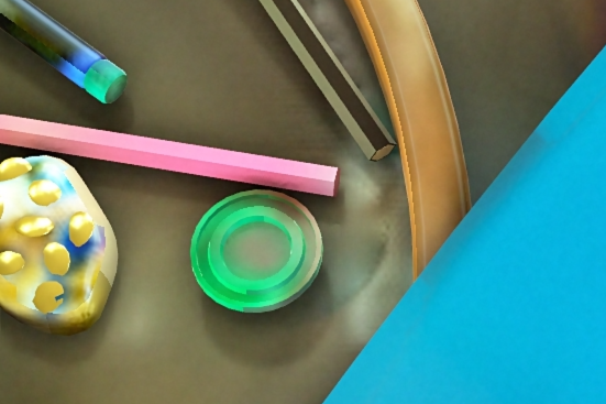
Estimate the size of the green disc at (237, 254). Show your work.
True span ≈ 3.1 cm
Edge pixels: (191, 262), (322, 240)
Span in the image = √((322 - 191)² + (262 - 240)²) = 133 px
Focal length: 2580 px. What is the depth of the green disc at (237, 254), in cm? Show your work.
Depth = focal length · true span / span in the image = 2580 · 3.1 / 133 = 60.1 cm
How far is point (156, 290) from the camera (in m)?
0.607
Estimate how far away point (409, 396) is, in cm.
56.6
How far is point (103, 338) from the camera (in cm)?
60.1
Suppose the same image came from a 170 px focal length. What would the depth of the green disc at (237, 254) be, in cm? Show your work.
Depth = focal length · true span / span in the image = 170 · 3.1 / 133 = 4.0 cm
